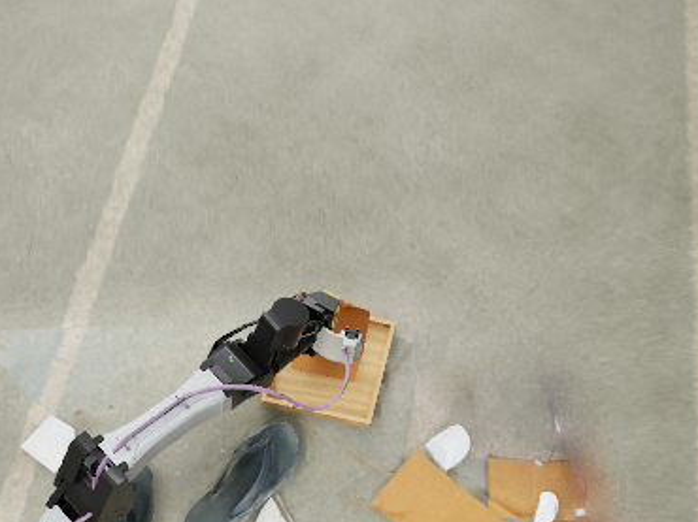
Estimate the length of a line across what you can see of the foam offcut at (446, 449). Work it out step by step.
Real span ~ 7.6 cm
Opposite edges: (434, 459), (467, 434)
Span in the image = sqrt((467 - 434)**2 + (459 - 434)**2) = 41 px
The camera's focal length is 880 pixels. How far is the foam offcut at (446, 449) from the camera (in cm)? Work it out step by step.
Depth = focal length * real span / span in the image = 880 * 7.6 / 41 = 163.1 cm
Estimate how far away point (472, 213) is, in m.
1.844
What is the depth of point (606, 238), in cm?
186.3
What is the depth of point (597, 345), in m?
1.740
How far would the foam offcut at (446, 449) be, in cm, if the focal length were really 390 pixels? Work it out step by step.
Depth = focal length * real span / span in the image = 390 * 7.6 / 41 = 72.3 cm
